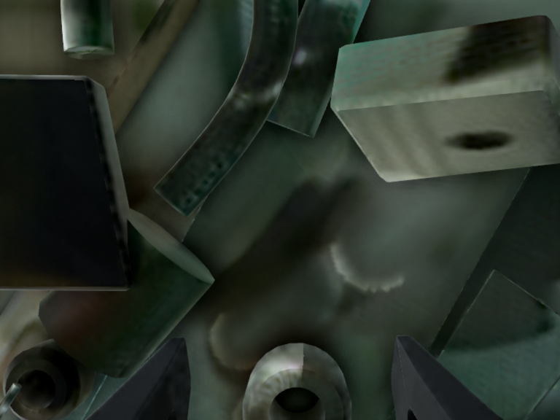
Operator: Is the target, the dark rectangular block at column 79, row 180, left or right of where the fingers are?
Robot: Left.
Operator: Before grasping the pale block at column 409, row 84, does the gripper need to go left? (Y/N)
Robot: N
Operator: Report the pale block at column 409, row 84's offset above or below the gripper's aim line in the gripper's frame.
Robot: Looks like 5.9 centimeters up.
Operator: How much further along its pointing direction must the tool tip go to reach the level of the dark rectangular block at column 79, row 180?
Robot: That'd be 0.6 centimeters.
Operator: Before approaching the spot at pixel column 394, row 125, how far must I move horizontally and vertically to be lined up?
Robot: Approximately 1.9 centimeters right and 5.1 centimeters up.
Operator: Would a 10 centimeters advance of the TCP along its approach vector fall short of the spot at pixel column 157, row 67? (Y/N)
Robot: N
